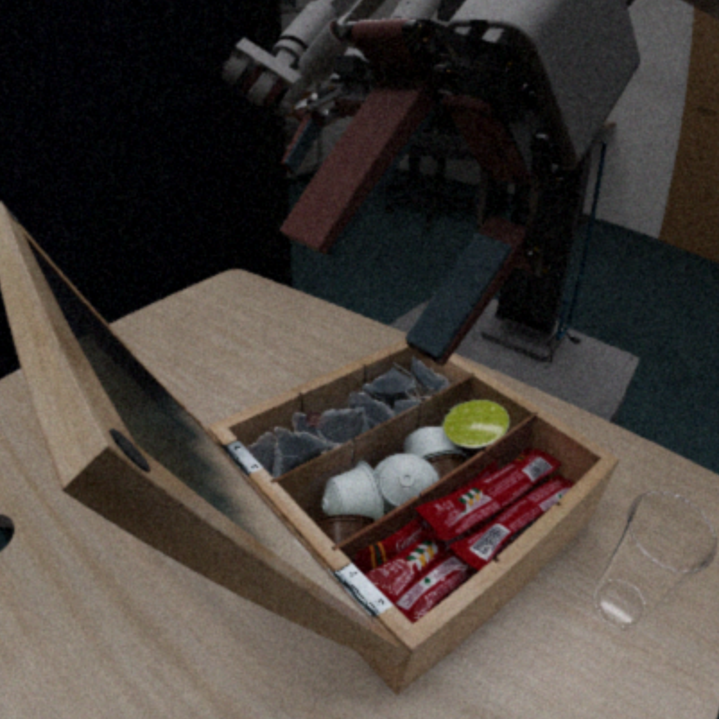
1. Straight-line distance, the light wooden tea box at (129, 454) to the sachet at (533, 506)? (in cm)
33.1
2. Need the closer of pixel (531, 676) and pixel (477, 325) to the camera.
pixel (531, 676)
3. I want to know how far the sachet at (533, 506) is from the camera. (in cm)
35.3
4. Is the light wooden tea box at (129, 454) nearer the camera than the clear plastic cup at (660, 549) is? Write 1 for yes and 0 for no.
1
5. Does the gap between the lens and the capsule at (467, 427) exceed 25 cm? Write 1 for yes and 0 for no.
1
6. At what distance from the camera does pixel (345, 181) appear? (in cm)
14.9
